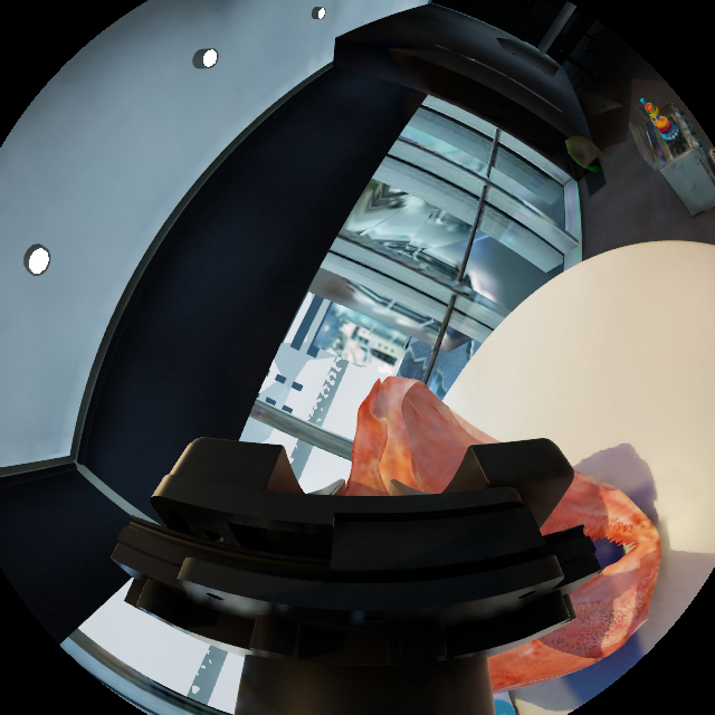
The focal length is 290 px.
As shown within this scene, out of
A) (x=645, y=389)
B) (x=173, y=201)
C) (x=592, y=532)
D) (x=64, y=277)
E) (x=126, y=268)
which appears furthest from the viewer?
(x=173, y=201)

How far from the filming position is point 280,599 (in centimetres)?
2.2

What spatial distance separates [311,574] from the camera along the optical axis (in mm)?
31

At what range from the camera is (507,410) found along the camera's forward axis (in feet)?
1.31

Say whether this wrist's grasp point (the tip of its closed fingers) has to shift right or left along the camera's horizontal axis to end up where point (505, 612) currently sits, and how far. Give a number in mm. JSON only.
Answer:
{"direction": "right", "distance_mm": 18}

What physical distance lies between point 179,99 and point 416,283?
5.462ft

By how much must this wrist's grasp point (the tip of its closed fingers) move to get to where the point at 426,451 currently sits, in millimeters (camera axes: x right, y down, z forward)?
(65, 25, 126)

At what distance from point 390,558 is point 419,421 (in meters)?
0.24

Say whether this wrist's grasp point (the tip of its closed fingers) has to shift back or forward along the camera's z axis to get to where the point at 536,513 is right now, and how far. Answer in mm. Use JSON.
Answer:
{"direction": "back", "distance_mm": 106}

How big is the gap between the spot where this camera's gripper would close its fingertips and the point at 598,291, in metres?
0.37

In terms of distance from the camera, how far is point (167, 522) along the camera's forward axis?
0.04 metres

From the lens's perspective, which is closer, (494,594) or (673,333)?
(494,594)

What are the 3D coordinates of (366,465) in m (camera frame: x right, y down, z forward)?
(0.005, 0.061, 0.153)

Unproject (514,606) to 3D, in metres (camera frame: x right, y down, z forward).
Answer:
(0.023, 0.036, 0.025)

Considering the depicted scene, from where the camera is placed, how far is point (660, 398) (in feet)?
0.47

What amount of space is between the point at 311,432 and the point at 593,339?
1164 mm

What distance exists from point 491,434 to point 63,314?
166.7 cm

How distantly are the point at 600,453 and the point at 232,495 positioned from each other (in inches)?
12.22

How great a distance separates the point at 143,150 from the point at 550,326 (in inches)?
66.28

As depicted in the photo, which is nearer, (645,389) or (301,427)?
(645,389)

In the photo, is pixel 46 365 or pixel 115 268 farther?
pixel 115 268

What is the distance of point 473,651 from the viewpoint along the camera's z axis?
0.02m

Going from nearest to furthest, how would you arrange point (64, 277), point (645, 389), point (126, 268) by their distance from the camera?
point (645, 389) → point (64, 277) → point (126, 268)

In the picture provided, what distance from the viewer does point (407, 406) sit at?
0.850 ft

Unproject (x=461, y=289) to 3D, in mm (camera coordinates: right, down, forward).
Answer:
(556, -360, 1423)

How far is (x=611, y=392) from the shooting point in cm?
21.0

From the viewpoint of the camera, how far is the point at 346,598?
0.02 metres
